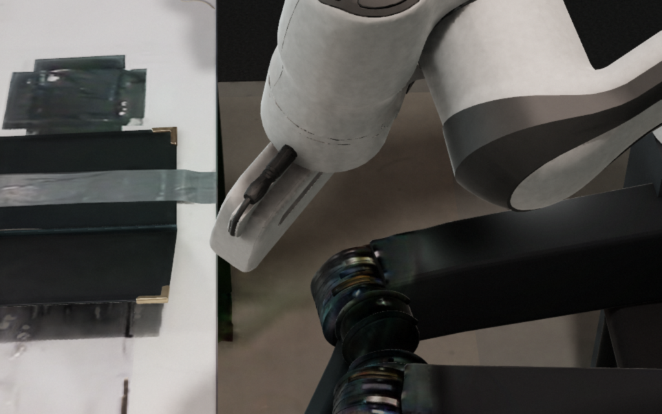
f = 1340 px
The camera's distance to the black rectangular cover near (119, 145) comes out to 1.42 m.
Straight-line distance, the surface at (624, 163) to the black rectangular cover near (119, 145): 1.37 m.
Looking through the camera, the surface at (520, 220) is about 1.60 m away.
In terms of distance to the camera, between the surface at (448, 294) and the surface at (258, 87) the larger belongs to the surface at (258, 87).
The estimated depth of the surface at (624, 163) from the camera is 2.54 m.
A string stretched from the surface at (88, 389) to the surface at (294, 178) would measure 0.40 m.
